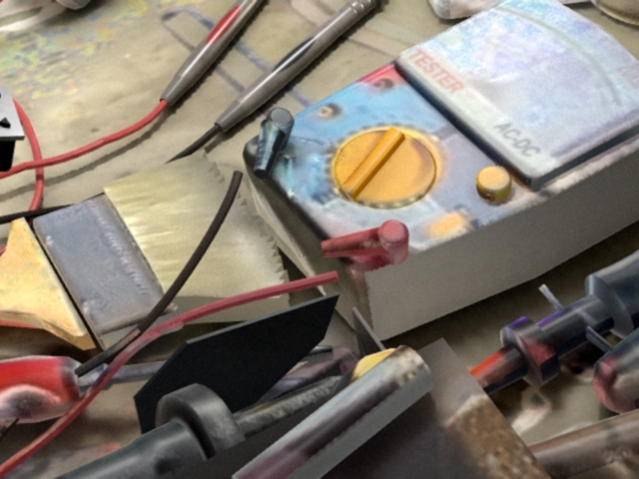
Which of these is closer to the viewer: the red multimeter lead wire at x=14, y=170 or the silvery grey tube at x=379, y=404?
The silvery grey tube.

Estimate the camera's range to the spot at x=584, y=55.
0.496 m.

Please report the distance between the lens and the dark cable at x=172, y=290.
0.457 m.

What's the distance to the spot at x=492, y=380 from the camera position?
0.450 m.

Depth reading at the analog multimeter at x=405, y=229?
0.438 m.

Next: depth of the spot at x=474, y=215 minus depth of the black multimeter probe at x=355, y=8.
-0.130 m.

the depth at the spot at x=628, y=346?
0.443 m.

